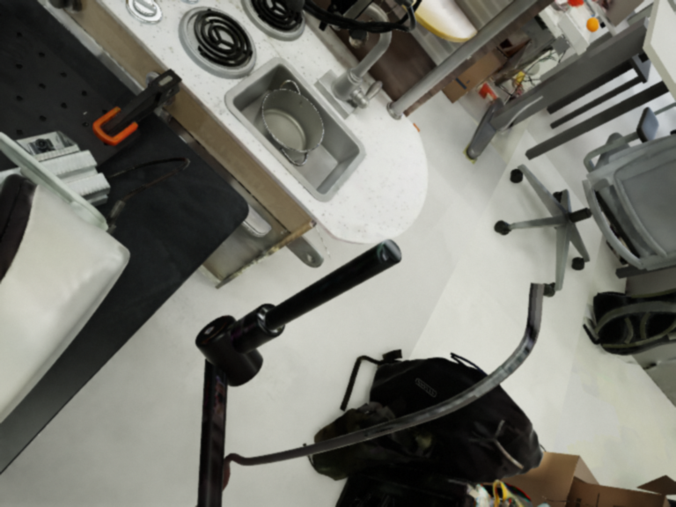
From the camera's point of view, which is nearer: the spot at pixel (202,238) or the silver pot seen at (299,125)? the spot at pixel (202,238)
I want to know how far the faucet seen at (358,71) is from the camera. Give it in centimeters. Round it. approximately 78 centimetres
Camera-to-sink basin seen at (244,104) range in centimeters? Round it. approximately 78 centimetres
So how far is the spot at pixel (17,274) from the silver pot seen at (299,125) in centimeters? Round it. approximately 68 centimetres
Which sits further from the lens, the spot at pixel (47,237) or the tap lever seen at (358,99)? the tap lever seen at (358,99)
